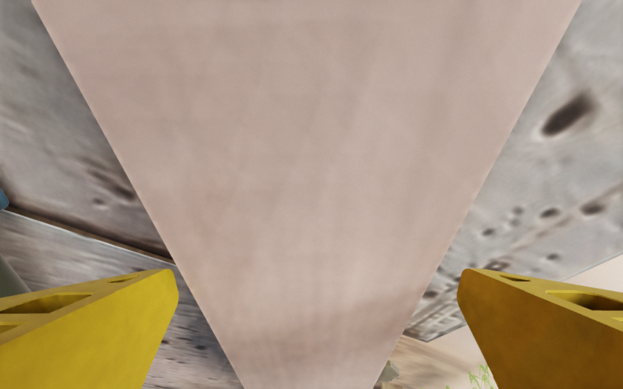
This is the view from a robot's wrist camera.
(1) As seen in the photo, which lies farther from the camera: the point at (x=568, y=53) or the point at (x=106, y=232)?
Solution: The point at (x=106, y=232).
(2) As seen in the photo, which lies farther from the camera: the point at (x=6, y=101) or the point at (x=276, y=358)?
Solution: The point at (x=276, y=358).
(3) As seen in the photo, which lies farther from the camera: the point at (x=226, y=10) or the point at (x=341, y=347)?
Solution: The point at (x=341, y=347).
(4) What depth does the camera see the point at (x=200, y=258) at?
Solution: 65 millimetres.
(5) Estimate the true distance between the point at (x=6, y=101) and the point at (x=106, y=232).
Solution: 53 millimetres.
